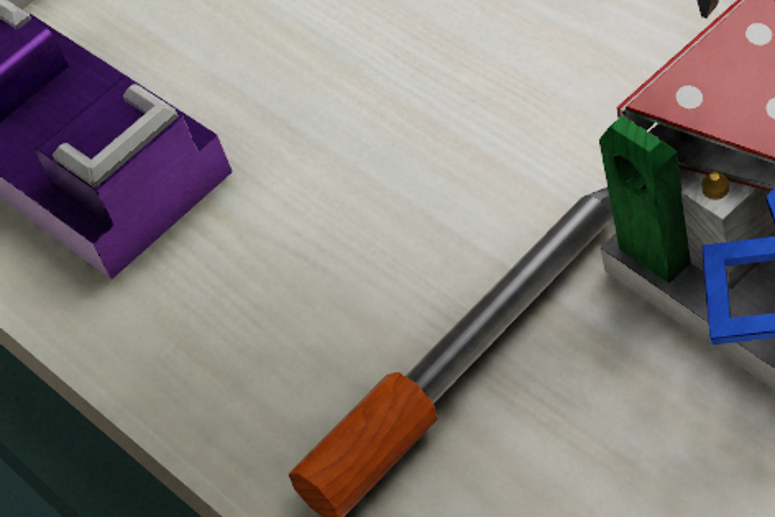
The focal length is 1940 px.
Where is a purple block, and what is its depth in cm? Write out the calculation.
Location: (109, 145)
Edges: (29, 218), (123, 74)
Apparent span = √((123 − 29)² + (218 − 74)²) = 172 px
Real span ≈ 5.3 cm
Depth = focal length × real span / apparent span = 1940 × 5.3 / 172 = 59.8 cm
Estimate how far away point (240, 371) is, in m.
0.546
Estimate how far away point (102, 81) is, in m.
0.603
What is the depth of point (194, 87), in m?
0.622
